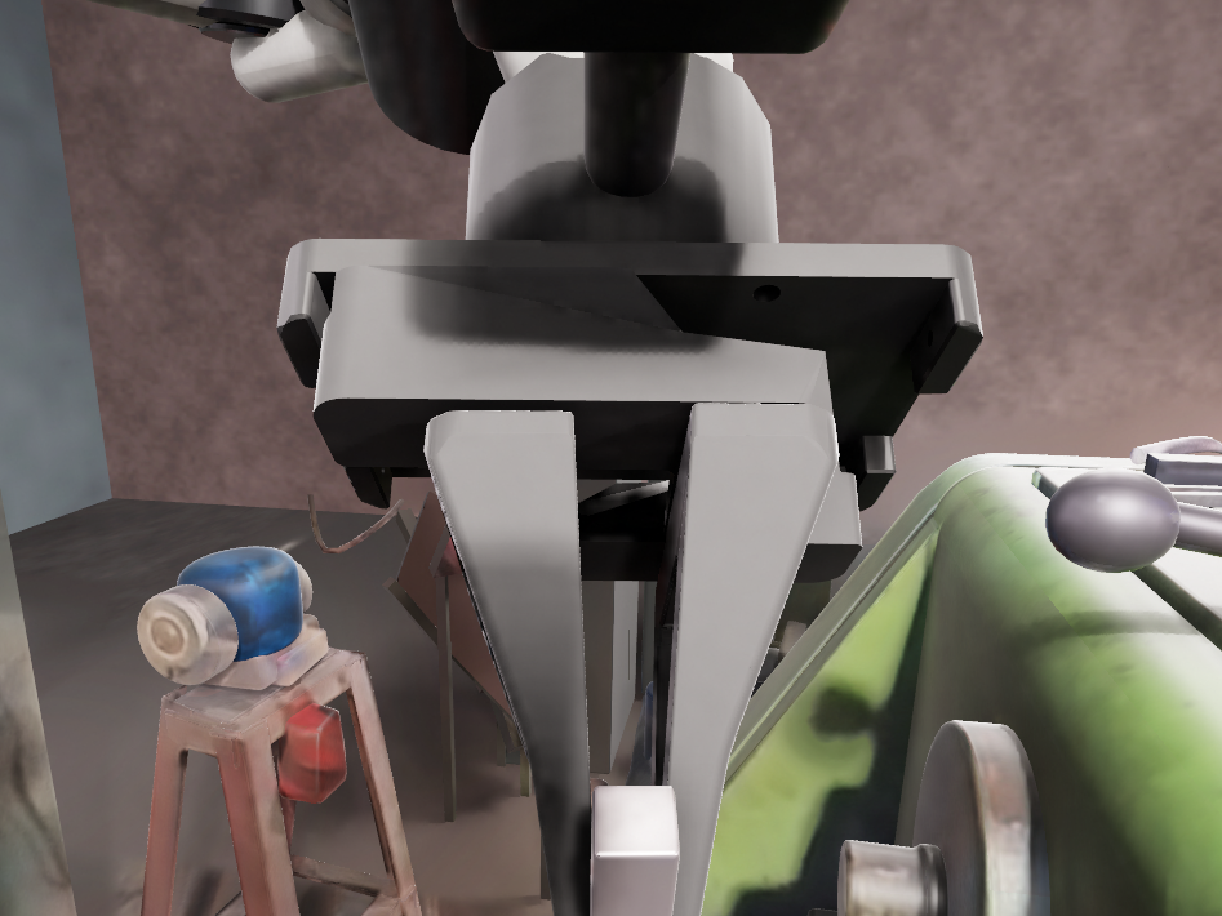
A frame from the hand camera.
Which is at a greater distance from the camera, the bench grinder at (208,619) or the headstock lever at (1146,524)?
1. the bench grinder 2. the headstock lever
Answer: 1.
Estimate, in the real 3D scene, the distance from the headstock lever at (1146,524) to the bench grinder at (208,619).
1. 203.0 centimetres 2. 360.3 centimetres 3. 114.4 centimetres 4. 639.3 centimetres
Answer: 3.
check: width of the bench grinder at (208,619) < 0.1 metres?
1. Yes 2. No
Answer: 2.
